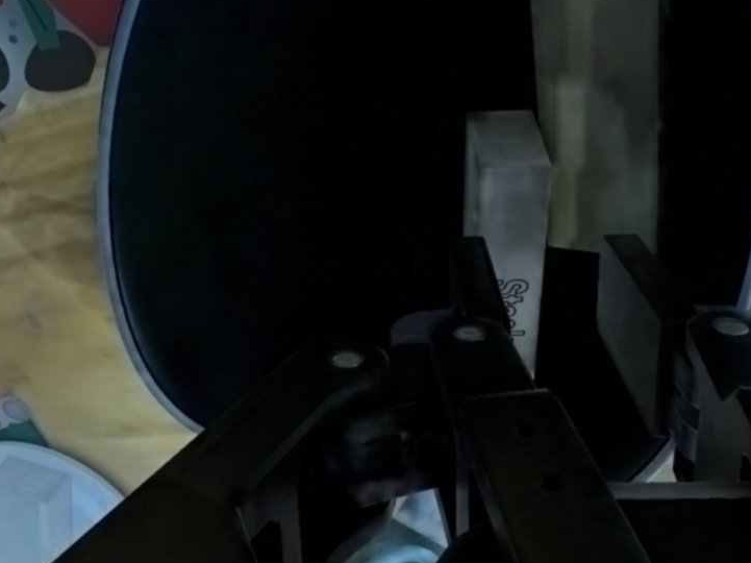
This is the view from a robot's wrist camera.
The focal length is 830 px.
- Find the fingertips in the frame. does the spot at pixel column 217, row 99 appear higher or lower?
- Higher
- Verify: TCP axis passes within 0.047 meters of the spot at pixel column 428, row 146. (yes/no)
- Yes
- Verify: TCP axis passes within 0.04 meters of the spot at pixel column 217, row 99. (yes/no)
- No
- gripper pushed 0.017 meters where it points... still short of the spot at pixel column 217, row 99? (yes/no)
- Yes
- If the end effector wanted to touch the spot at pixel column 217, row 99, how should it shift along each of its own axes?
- 0.072 meters left; 0.028 meters up; 0.041 meters forward
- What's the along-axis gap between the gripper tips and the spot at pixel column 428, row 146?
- 0.029 meters
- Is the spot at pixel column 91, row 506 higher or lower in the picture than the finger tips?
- Lower
